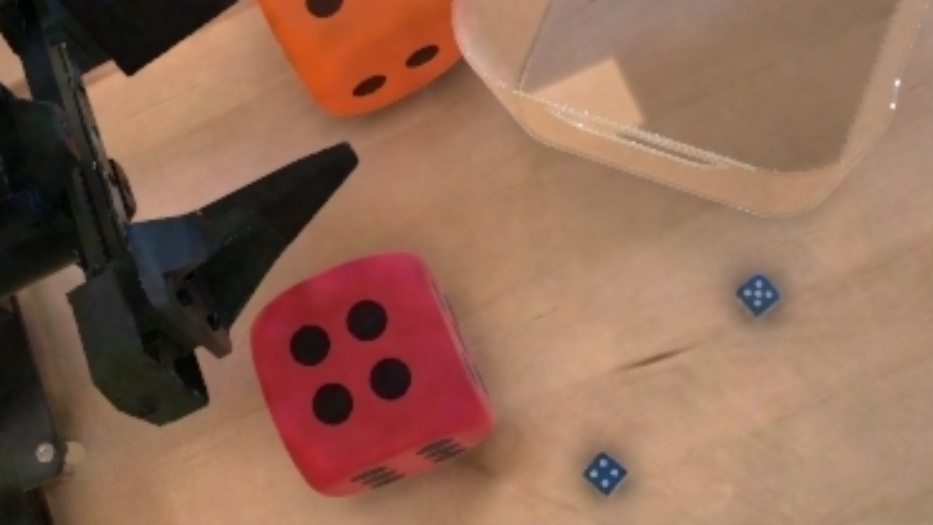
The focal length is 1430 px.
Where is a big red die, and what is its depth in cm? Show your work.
Pixel: (384, 339)
Edges: (269, 412), (463, 334)
Span in the image = sqrt((463 - 269)^2 + (412 - 334)^2) = 209 px
True span: about 8.9 cm
Distance from the camera = focal length * true span / span in the image = 1430 * 8.9 / 209 = 60.9 cm
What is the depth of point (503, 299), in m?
0.643
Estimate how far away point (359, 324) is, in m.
0.573
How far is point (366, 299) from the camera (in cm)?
57.5
